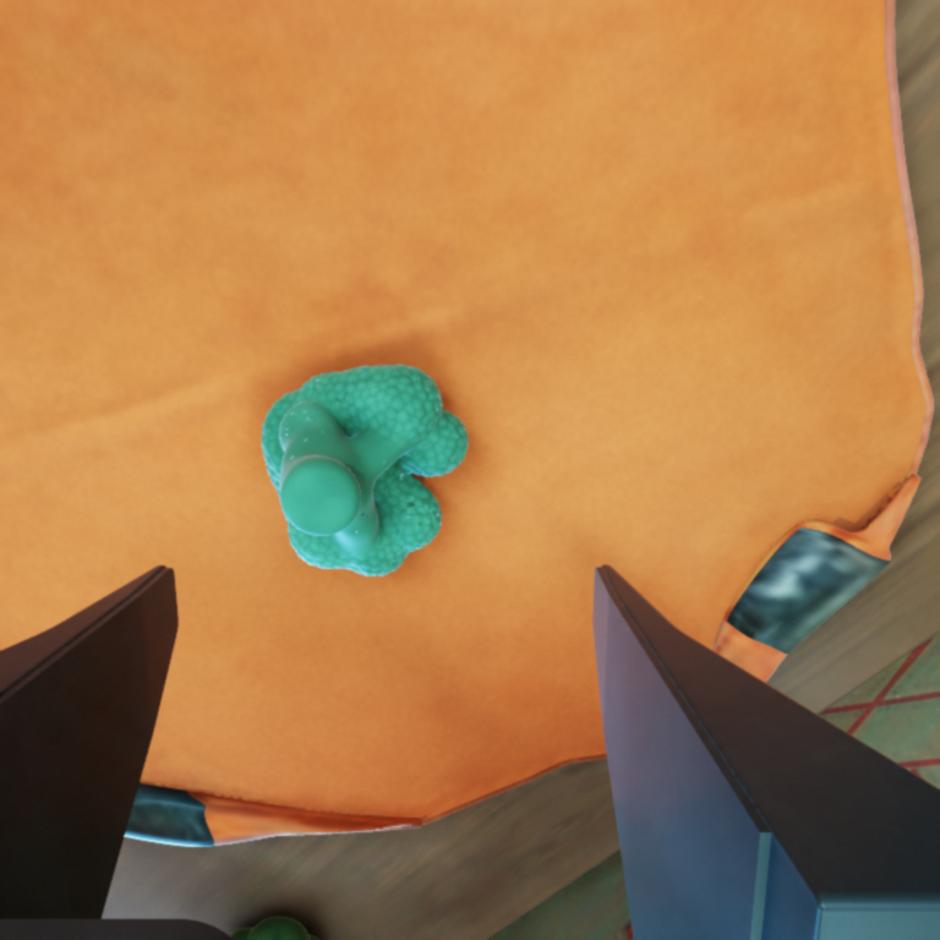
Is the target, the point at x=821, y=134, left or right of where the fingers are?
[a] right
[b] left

[a] right

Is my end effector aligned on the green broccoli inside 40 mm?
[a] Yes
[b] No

[a] Yes

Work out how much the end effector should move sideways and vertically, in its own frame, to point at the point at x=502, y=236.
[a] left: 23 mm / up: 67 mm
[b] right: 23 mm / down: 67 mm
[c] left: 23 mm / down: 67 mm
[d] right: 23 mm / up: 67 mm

[d] right: 23 mm / up: 67 mm

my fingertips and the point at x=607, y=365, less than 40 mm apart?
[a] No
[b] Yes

[a] No

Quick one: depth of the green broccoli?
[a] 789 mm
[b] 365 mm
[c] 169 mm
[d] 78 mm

[c] 169 mm

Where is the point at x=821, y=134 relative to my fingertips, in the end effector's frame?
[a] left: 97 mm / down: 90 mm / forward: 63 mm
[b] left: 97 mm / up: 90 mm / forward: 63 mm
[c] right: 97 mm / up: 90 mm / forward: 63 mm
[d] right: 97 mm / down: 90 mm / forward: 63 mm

[c] right: 97 mm / up: 90 mm / forward: 63 mm

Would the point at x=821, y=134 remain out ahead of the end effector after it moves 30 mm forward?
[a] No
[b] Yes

[b] Yes

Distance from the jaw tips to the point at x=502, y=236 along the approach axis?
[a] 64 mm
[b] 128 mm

[a] 64 mm

